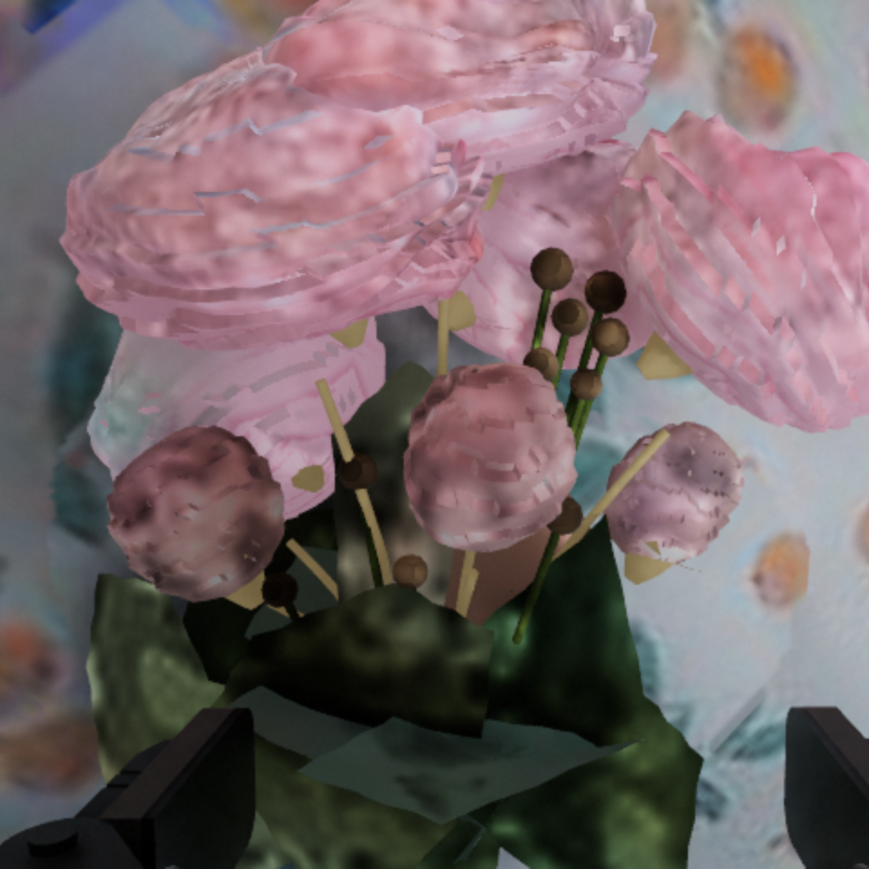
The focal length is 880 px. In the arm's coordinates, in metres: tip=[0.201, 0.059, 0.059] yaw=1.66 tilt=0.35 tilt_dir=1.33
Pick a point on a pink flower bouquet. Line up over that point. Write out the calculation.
Pink flower bouquet: pixel (353, 654)
Where the gripper would land: (497, 712)
Gap right in the image ≈ -0.025 m
Gap up in the image ≈ 0.013 m
Image right, in the arm's axes = (cos(yaw), sin(yaw)) = (cos(1.66), sin(1.66)) = (-0.089, 0.996)
Image up, in the arm's axes = (-sin(yaw), cos(yaw)) = (-0.996, -0.089)
Move = gap right * image right + gap up * image up = -0.025 * (-0.089, 0.996) + 0.013 * (-0.996, -0.089) = (-0.011, -0.026) m
Goal = tip + move = (0.201, 0.059) + (-0.011, -0.026) = (0.190, 0.033) m
Length of the move = sqrt((-0.011)^2 + (-0.026)^2) = 0.028 m
Lined up before the move (within 0.02 m)? 0.028 >= 0.02, so no
